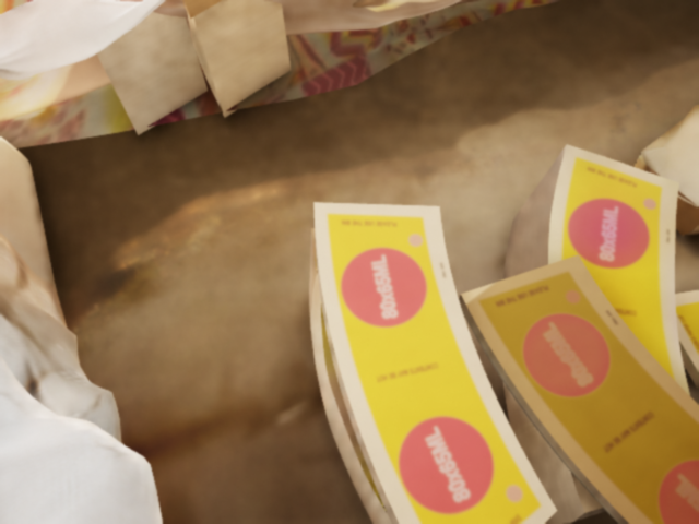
The spot at pixel (x=16, y=155): how much farther than the spot at pixel (x=576, y=357)? -> 16.0 cm
Find which of the spot at pixel (x=521, y=263) and the spot at pixel (x=580, y=265) lies farther from the camera. -> the spot at pixel (x=521, y=263)
If I'm looking through this camera, how far away is the spot at pixel (x=315, y=260)? -> 34.2 cm
For the log: distance between the spot at pixel (x=380, y=32) and the spot at pixel (x=16, y=155)? -> 25.6 cm
Depth estimate for the spot at pixel (x=380, y=32), please. -> 51.2 cm
How far away does the spot at pixel (x=398, y=451) sit from the point where this was shot? -> 28.3 cm
Estimate, in the real 3D scene, the distance from the spot at pixel (x=398, y=451) to the spot at pixel (x=521, y=263). -> 15.6 cm
